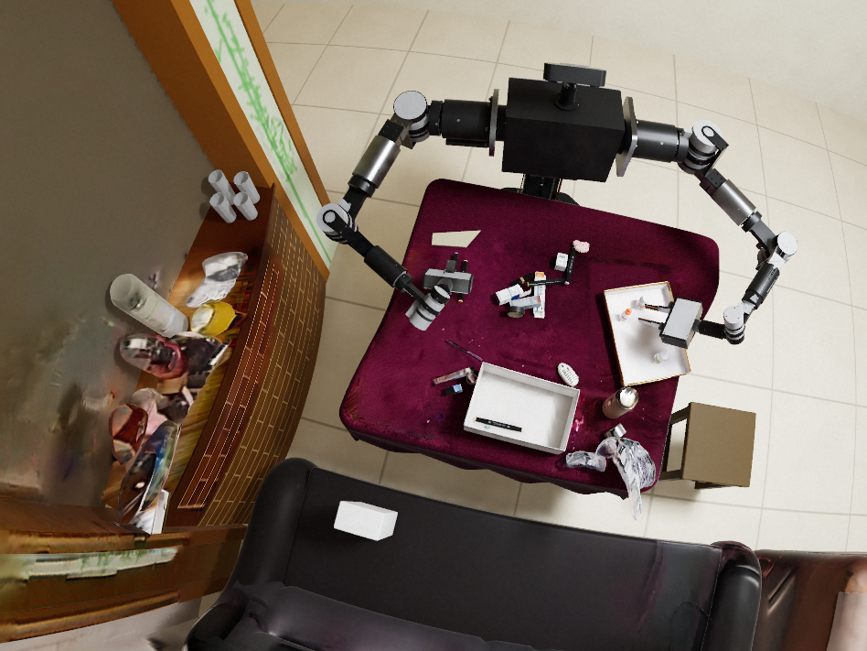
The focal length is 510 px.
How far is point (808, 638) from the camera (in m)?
1.18
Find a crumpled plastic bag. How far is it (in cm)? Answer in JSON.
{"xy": [632, 452], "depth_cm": 132.4}
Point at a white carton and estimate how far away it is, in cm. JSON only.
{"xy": [349, 515], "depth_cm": 142.3}
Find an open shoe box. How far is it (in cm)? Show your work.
Pixel: (531, 406)
Opposite edges: (472, 395), (571, 424)
Span in pixels = √((571 - 472)² + (424 - 395)²) = 103 px
Actual span ≈ 30.6 cm
Distance = focal length · actual span / span in pixels = 510 · 30.6 / 103 = 151.5 cm
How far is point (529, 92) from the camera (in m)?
1.34
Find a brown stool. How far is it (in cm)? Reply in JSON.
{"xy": [730, 435], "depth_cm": 172.0}
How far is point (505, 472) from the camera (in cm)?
152.6
